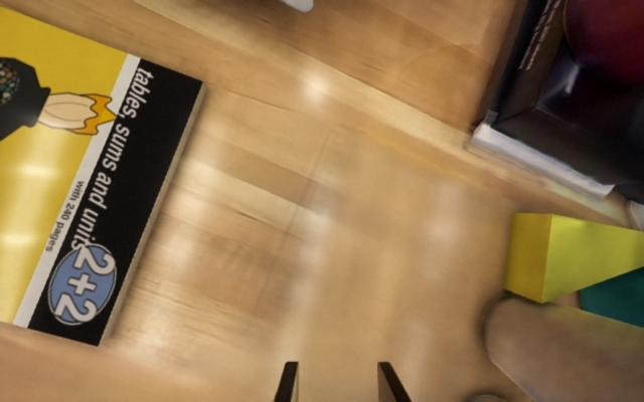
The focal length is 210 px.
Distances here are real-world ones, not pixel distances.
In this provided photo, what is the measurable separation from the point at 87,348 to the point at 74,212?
111 mm

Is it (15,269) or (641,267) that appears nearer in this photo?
(15,269)

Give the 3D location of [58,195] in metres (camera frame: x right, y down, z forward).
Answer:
(-0.205, -0.004, 0.165)

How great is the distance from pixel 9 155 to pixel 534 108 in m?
0.397

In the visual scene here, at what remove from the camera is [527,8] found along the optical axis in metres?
0.201

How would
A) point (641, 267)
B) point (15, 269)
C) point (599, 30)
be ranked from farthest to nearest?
point (641, 267) > point (15, 269) > point (599, 30)

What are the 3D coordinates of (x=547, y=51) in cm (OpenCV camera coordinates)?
(17.7, -11.7, 16.6)

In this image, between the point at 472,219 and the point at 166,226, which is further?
the point at 472,219

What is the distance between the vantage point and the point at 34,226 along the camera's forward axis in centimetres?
16.3

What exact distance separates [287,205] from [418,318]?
161 millimetres

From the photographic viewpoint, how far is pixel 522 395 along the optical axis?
20.6cm

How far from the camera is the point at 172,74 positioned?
6.97 inches

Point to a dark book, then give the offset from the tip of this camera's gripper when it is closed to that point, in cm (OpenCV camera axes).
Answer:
[522, 29], offset (18.0, -25.6, 8.5)

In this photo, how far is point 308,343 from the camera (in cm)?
18.9

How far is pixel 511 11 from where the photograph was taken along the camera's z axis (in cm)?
21.9

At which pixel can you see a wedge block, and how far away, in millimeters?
(541,264), 178 millimeters

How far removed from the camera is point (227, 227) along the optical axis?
186mm

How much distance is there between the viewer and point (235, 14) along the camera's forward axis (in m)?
0.193

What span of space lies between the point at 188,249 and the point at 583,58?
0.336 metres
